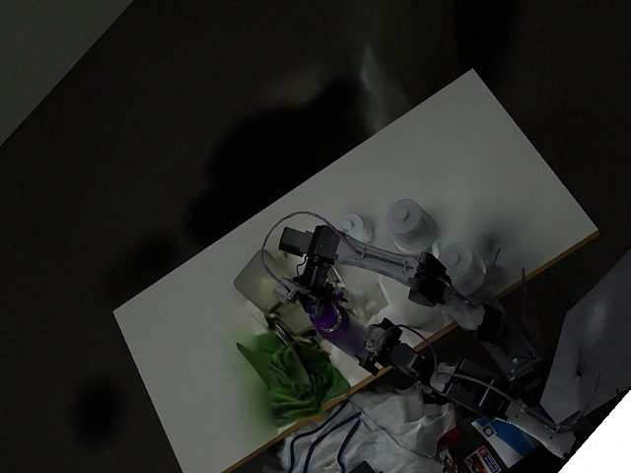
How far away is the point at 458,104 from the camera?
2718mm

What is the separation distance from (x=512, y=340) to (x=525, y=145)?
56.8 cm

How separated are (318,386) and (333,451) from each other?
0.18 meters

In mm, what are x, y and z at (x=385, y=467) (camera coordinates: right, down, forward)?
(185, 615, 2511)

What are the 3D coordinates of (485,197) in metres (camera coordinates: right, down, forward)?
(0.467, -0.107, 2.591)

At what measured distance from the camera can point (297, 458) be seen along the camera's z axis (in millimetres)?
2559

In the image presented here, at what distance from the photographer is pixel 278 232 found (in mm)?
2776

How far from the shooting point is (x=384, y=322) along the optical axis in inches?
92.86

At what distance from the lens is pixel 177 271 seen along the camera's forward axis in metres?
2.85

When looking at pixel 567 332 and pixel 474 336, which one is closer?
pixel 474 336

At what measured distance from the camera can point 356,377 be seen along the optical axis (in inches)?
99.91

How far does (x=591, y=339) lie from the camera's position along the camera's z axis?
261.3 cm

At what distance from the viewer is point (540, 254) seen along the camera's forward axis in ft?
8.14

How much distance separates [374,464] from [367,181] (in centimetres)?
79.7

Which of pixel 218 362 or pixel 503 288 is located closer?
pixel 503 288

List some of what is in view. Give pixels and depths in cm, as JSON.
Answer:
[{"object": "purple thermos lid", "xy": [324, 323], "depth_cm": 225.7}, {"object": "tapered cylinder", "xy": [417, 230], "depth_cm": 249.7}, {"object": "green cloth", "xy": [287, 389], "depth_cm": 257.5}]

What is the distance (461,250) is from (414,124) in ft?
1.62

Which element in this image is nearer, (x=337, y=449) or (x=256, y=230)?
(x=337, y=449)
